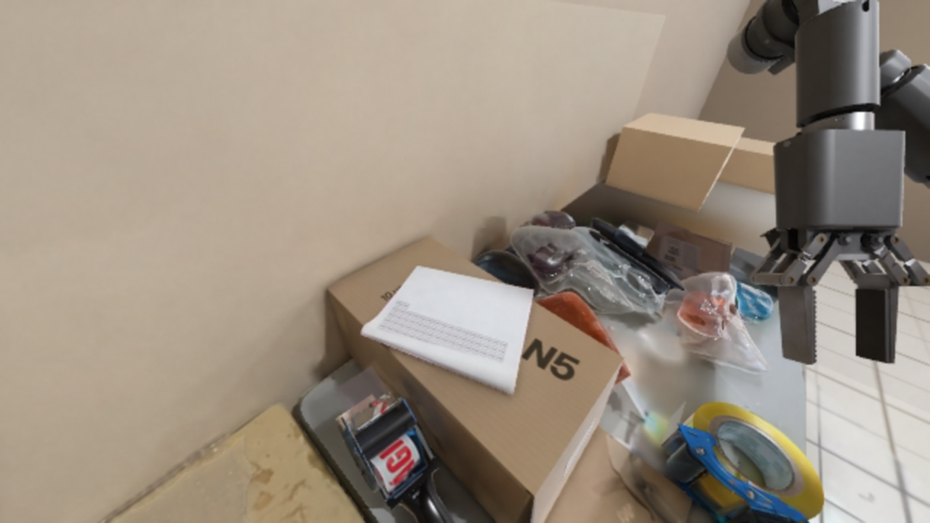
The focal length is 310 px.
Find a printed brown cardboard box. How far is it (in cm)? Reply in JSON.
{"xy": [547, 440], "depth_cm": 29.4}
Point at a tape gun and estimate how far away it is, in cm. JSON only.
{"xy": [741, 496], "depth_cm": 34.1}
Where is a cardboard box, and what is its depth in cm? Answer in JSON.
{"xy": [692, 154], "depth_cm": 95.4}
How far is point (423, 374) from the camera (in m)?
0.345
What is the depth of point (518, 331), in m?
0.396
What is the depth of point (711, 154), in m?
0.924
